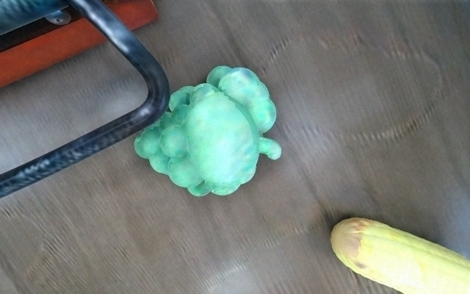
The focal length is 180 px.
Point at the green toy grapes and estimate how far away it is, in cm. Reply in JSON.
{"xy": [219, 153], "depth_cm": 7.0}
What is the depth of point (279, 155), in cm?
8.6
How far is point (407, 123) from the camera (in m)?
0.122
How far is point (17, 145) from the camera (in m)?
0.104
